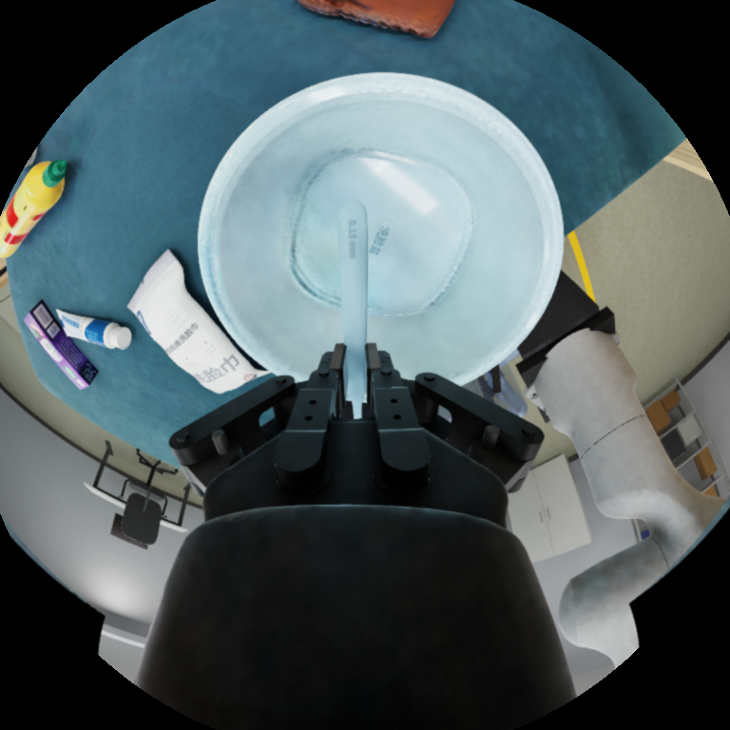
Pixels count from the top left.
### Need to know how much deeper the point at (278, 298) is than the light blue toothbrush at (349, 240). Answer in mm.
110 mm

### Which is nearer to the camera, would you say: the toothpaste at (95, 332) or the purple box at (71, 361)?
the toothpaste

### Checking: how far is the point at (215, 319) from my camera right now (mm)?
285 mm

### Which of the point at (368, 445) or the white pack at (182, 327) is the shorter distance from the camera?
the point at (368, 445)

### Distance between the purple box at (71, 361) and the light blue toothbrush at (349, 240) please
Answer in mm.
542 mm

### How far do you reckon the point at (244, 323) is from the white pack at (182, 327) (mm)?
112 mm

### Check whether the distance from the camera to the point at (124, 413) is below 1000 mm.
yes

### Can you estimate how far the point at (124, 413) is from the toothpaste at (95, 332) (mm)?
313 mm

